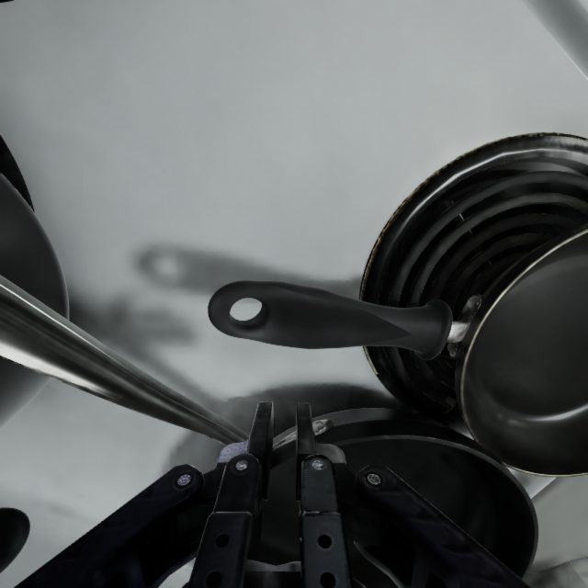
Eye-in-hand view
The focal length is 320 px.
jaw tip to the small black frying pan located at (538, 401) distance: 0.237 m
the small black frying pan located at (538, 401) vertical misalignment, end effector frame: 0.053 m down
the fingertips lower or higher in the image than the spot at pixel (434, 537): higher
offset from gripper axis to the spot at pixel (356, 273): 0.052 m right, 0.056 m up
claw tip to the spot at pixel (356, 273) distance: 0.122 m
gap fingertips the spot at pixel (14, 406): 0.155 m
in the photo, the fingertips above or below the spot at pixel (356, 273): below
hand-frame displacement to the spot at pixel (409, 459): 0.105 m right, 0.109 m down, 0.096 m forward
